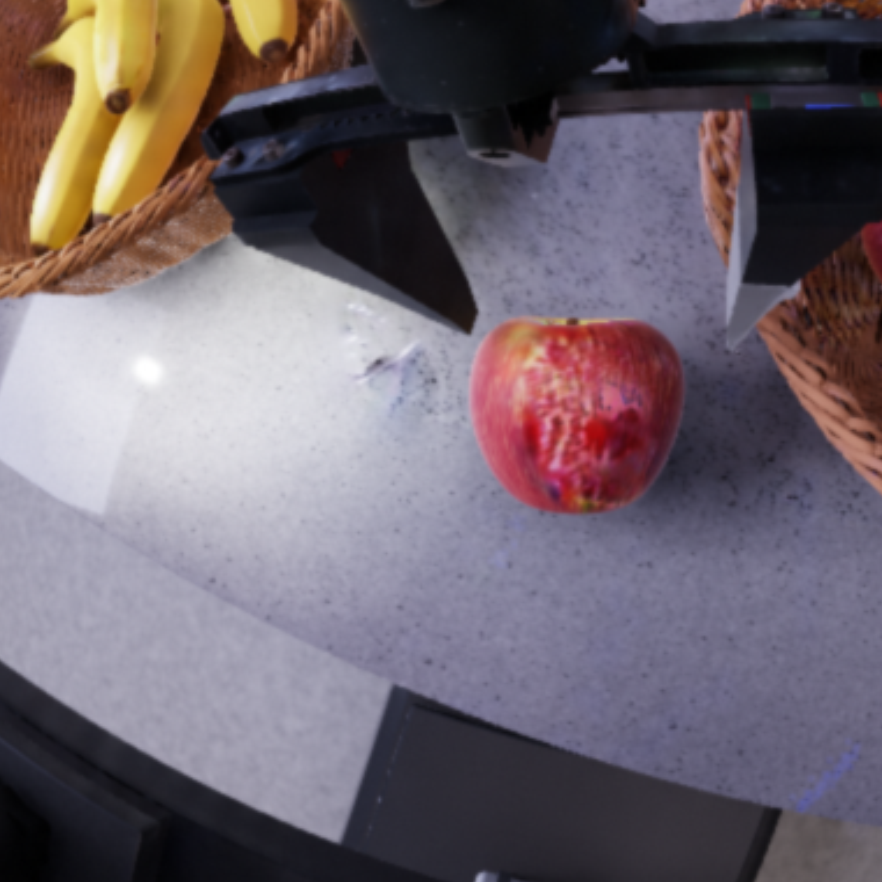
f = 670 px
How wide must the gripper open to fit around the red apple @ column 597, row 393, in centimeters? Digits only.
6.9
